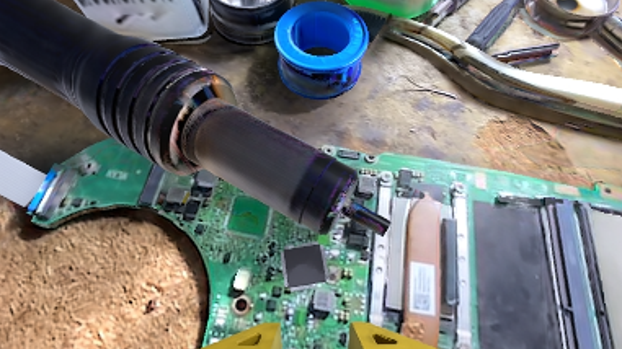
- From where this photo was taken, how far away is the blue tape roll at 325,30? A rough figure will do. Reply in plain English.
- About 15 cm from the camera.
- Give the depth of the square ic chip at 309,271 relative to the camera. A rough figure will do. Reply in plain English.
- It's 10 cm away.
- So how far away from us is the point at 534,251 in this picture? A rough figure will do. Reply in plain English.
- I'd estimate 11 cm.
